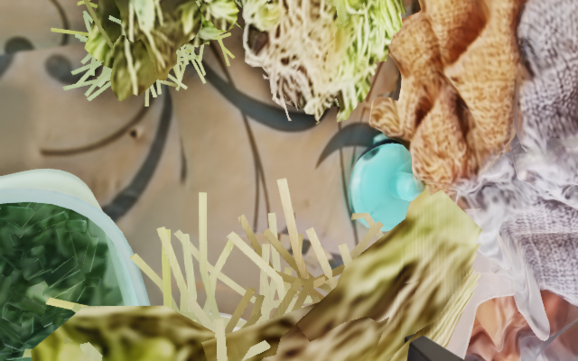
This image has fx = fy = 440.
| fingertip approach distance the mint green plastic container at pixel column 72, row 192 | 0.054 meters. |
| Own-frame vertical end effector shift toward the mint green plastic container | Up. |
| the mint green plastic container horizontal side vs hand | Left. |
